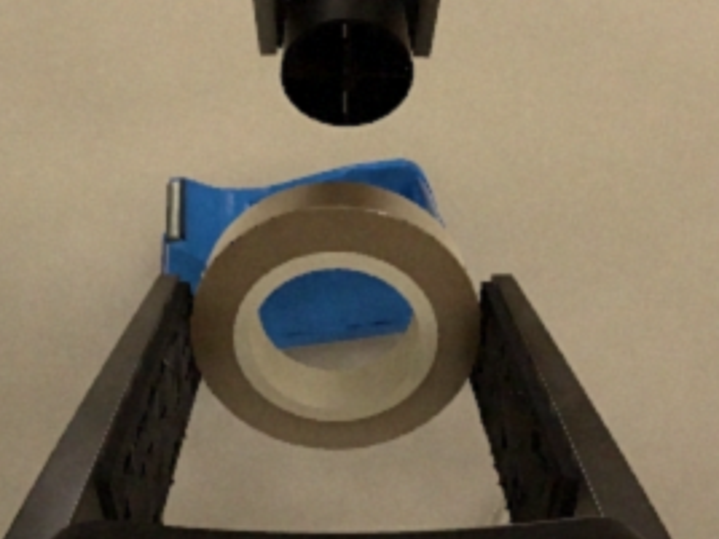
**Say the depth of the black spindle core at (347,81). I need it in mm. Leave out the unit.**
123

**Given the spot at (213,124) and the spot at (221,25), return the one closer to the camera.**
spot at (213,124)

**Which is nearer in depth, the spot at (240,178) or the tan tape roll at (248,258)?**
tan tape roll at (248,258)

**how far away is the spot at (481,20) from the camera in this shot
I need it in mm. Leave out the unit.**
355

**Tell me the distance from the viewpoint to the spot at (68,250). I need it in mm. Leave out the unit.**
239

**in the picture how much farther away the spot at (210,20) is than the spot at (315,390)
I need it in mm. Leave out the unit.**
222

**Q: distance between the tan tape roll at (248,258) and the black spindle core at (347,81)? I need it in mm. Leave out the unit.**
42

**I'd like to know the distance between the spot at (315,390) and the spot at (221,25). I need it in mm. Leave out the unit.**
280

